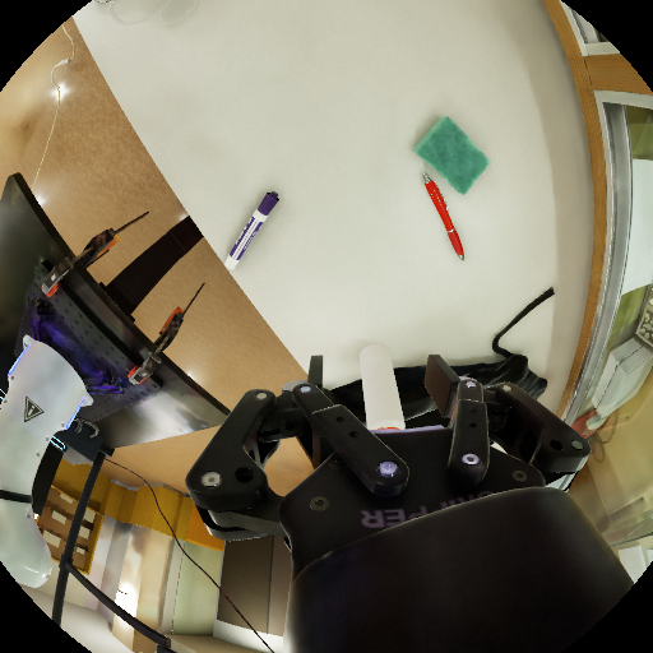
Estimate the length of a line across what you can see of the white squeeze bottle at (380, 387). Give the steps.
Physical span ≈ 4.9 cm
Endpoints: (363, 390), (396, 385)
Apparent span = √((396 − 363)² + (390 − 385)²) = 33 px
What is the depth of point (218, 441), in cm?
8.1
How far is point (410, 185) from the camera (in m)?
0.299
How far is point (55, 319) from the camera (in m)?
0.318
